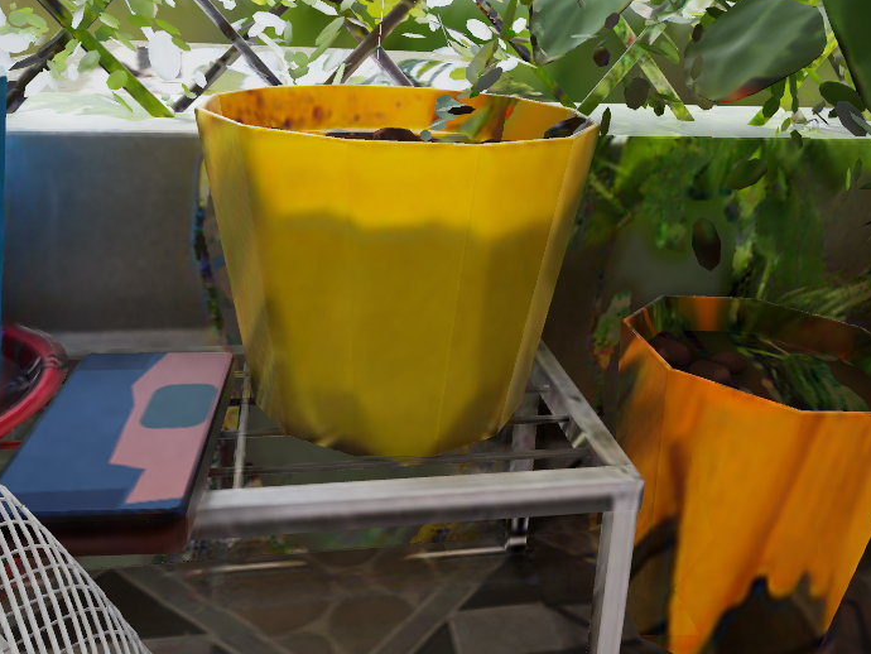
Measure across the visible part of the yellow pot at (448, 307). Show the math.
True size ≈ 16.8 cm
Opposite edges: (227, 270), (560, 270)
Size in pixels = 560 − 227 = 333 px
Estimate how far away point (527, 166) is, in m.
0.359
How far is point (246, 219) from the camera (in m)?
0.377
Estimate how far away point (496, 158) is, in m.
0.346
